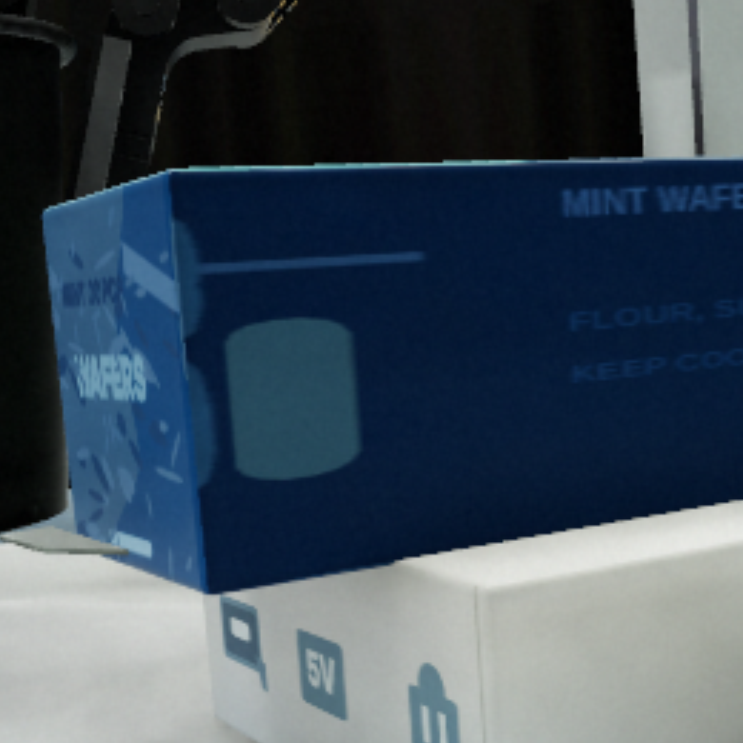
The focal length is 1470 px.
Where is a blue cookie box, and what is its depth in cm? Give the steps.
Position in the image: (432, 290)
Opposite edges: (574, 160), (582, 528)
Size in the image = √((582 - 574)² + (528 - 160)²) = 368 px
Actual size ≈ 5.1 cm
Depth = focal length · actual size / size in the image = 1470 · 5.1 / 368 = 20.4 cm
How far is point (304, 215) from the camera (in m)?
0.181
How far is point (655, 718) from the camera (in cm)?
18.7
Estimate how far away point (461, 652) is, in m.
0.180
